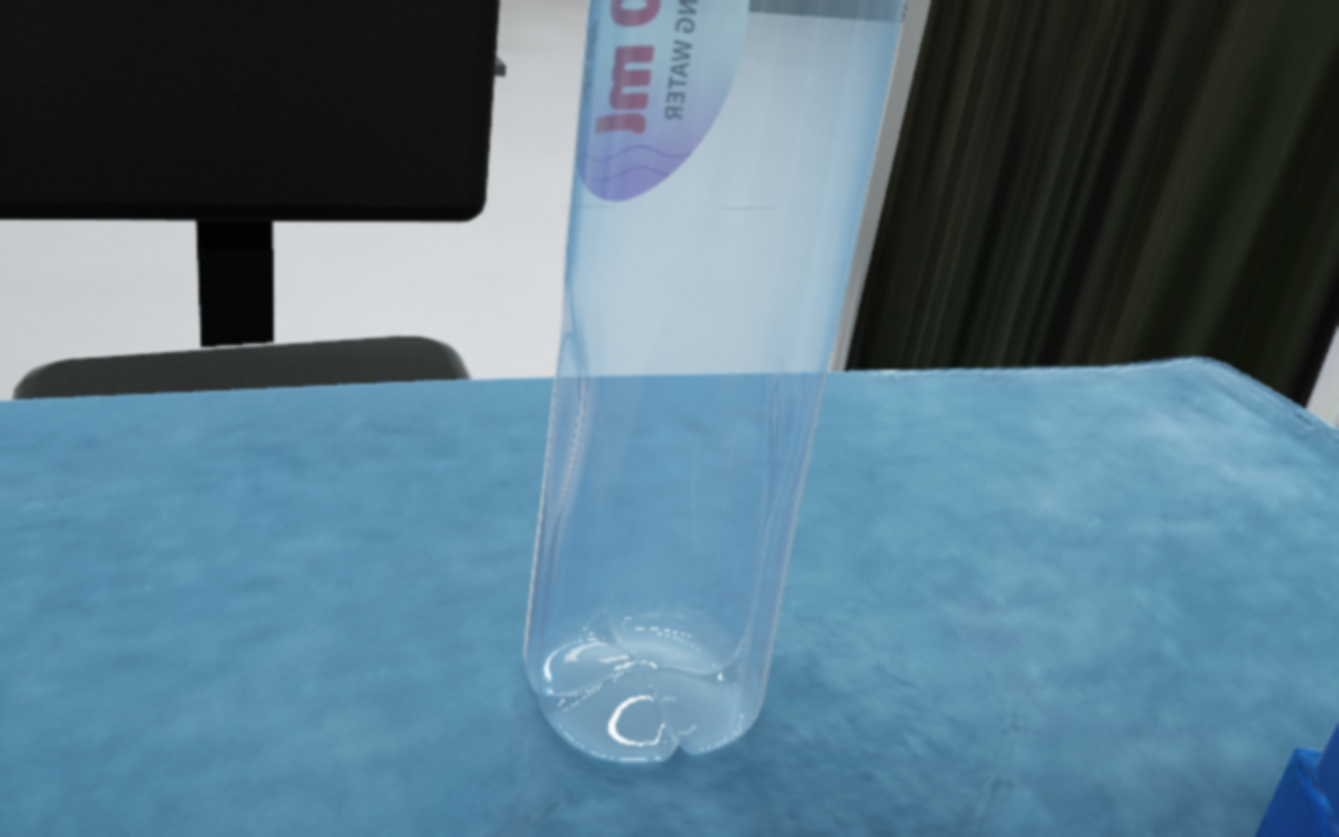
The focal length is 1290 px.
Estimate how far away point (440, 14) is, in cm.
98.3
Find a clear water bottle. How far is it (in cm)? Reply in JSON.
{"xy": [734, 264], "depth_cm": 24.6}
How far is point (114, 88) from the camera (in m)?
0.929
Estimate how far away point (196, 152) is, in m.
0.970
